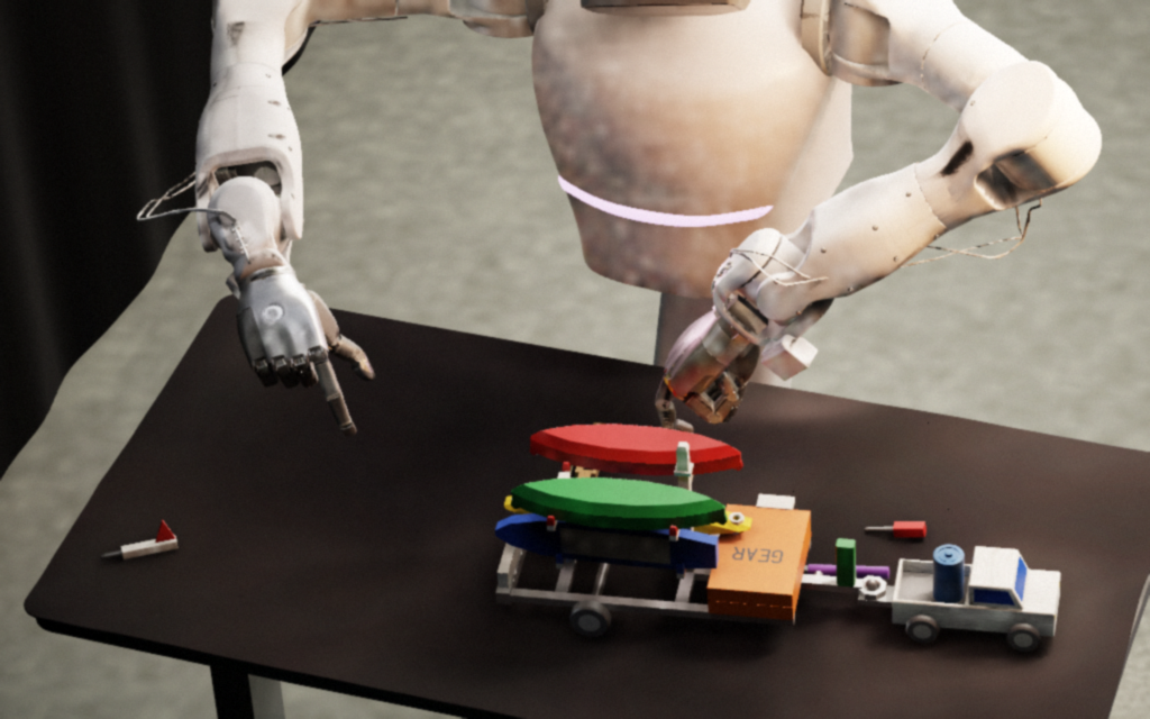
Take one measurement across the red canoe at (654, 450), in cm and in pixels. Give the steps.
True size ~ 23.0 cm
Edge pixels: (530, 442), (741, 457)
Apparent size = sqrt((741 - 530)**2 + (457 - 442)**2) = 212 px
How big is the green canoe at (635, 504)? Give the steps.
True size ~ 22.9 cm
Edge pixels: (512, 495), (725, 512)
Apparent size = sqrt((725 - 512)**2 + (512 - 495)**2) = 214 px
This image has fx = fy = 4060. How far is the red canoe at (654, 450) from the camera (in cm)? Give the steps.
Distance from the camera = focal length * true size / apparent size = 4060 * 23.0 / 212 = 440.5 cm
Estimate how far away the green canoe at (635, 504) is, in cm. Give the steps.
Distance from the camera = focal length * true size / apparent size = 4060 * 22.9 / 214 = 434.5 cm
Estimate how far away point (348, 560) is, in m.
4.51
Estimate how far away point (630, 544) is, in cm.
435.0
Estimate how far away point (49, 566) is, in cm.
452.9
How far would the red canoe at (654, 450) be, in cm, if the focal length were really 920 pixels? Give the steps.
Distance from the camera = focal length * true size / apparent size = 920 * 23.0 / 212 = 99.8 cm
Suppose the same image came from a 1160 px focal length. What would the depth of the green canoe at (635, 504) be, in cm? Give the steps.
Distance from the camera = focal length * true size / apparent size = 1160 * 22.9 / 214 = 124.1 cm
